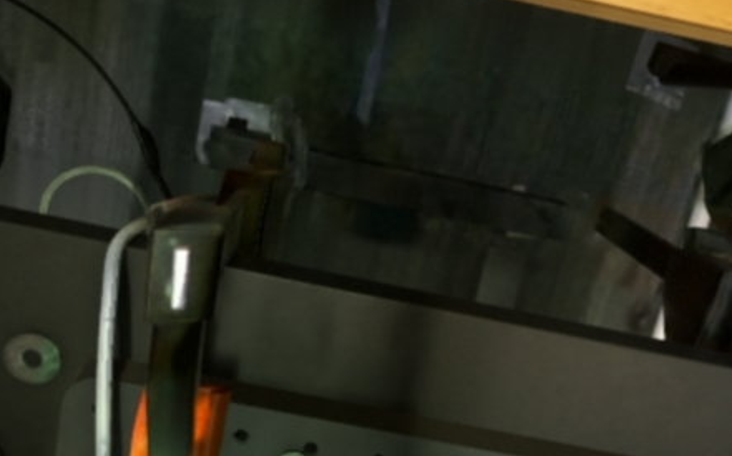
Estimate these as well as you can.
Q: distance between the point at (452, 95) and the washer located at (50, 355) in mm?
895
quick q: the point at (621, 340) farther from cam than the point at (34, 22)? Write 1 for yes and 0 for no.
0
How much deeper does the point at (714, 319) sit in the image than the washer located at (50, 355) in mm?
55
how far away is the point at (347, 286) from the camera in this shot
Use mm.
221
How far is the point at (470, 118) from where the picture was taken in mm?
1038
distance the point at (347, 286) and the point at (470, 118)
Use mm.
866
